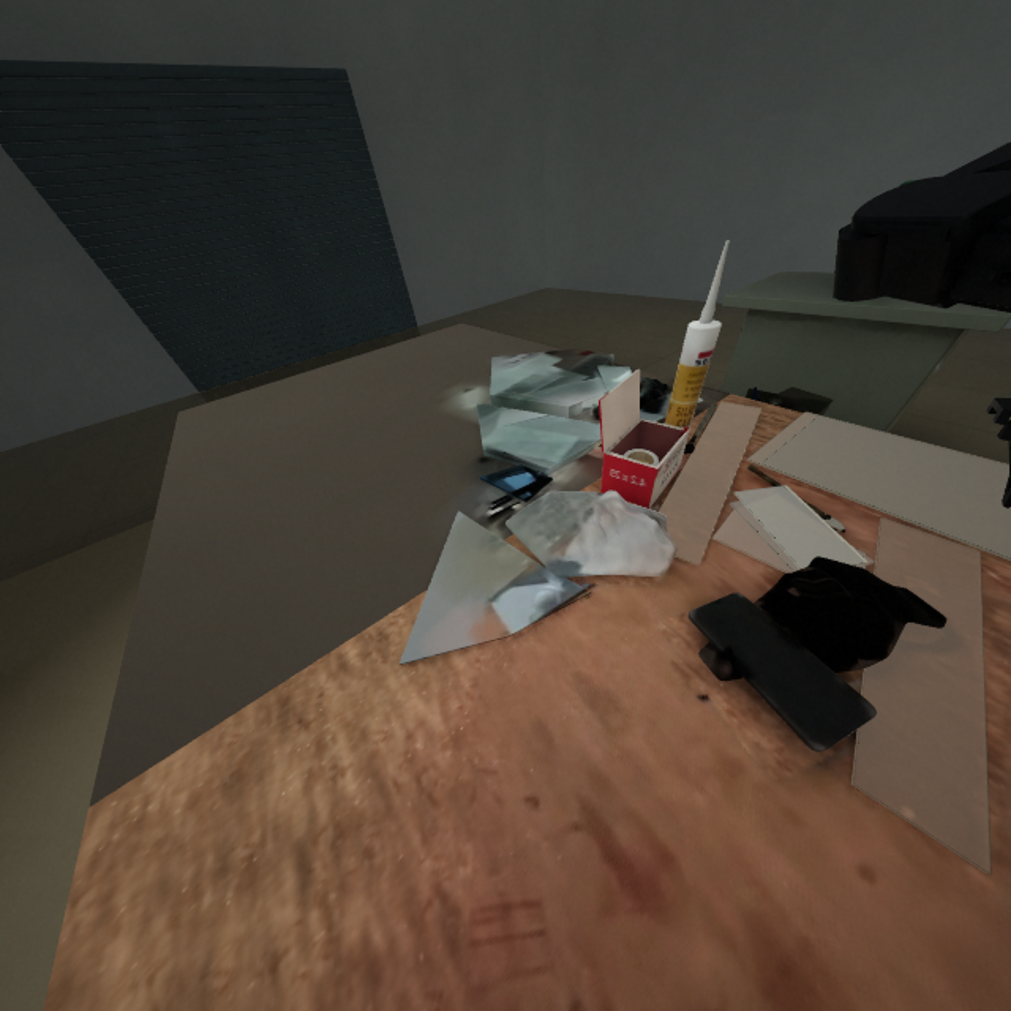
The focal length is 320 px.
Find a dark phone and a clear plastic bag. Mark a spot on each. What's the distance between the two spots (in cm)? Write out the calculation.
Dark phone: at (779, 659), depth ≈ 32.2 cm
Clear plastic bag: at (559, 533), depth ≈ 48.3 cm
Difference across the image ≈ 22.6 cm
Depth difference = 48.3 - 32.2 = 16.1 cm
Total distance = √(difference across the image² + depth difference²) = √(22.6² + 16.1²) = 27.7 cm
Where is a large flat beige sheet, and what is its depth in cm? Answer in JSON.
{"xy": [958, 507], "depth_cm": 45.0}
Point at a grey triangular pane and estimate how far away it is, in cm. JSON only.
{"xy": [466, 602], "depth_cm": 44.2}
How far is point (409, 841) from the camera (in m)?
0.281
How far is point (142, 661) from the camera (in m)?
0.443
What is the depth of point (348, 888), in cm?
26.5
